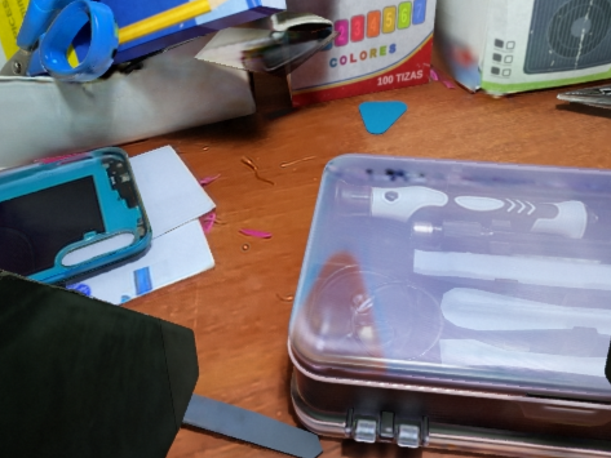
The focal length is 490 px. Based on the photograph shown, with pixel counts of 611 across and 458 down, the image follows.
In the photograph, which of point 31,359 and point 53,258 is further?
point 53,258

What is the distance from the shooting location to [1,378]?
53mm

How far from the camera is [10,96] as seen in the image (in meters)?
0.227

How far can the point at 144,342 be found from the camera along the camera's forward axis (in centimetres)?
8.2

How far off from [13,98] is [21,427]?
0.215 meters

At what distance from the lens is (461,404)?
139mm

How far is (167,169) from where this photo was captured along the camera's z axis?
0.837 feet

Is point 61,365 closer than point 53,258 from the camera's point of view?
Yes

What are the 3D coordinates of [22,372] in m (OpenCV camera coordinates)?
(-0.029, 0.014, 0.055)

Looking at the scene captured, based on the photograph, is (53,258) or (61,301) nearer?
(61,301)

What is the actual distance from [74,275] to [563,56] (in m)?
0.277

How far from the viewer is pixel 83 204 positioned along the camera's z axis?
23.9 centimetres

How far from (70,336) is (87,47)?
0.190 m

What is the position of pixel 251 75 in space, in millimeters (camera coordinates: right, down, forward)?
(-29, -87, 269)

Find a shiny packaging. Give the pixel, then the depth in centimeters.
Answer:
[279, 52], 22.8 centimeters

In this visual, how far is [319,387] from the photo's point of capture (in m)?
0.145

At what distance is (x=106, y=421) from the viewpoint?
0.072 meters

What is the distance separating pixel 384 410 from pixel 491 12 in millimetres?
219
